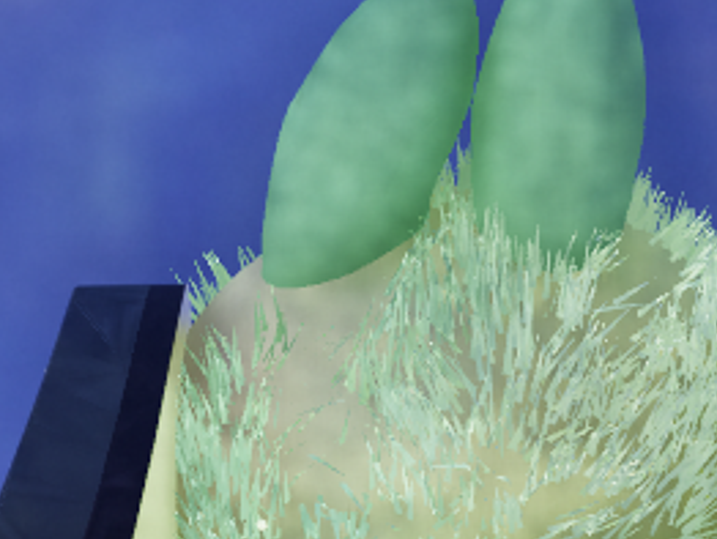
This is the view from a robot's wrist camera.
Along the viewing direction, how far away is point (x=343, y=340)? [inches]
Roughly 4.0in from the viewpoint.
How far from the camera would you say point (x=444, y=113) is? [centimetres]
About 10.3cm from the camera.
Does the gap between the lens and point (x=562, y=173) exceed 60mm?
yes
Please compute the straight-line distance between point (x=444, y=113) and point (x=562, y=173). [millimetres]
Straight line: 8mm.
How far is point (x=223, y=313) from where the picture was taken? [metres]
0.109m.
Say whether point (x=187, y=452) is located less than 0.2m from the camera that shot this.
yes
